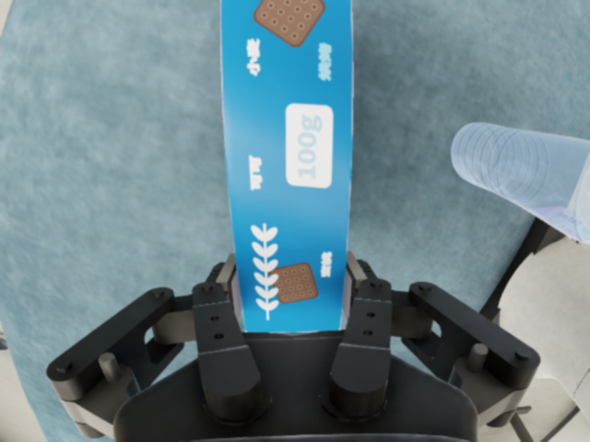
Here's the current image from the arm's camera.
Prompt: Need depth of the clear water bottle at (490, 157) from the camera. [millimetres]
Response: About 183 mm.

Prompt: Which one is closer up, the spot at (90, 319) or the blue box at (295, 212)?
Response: The blue box at (295, 212).

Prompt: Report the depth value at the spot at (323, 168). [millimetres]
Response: About 113 mm.

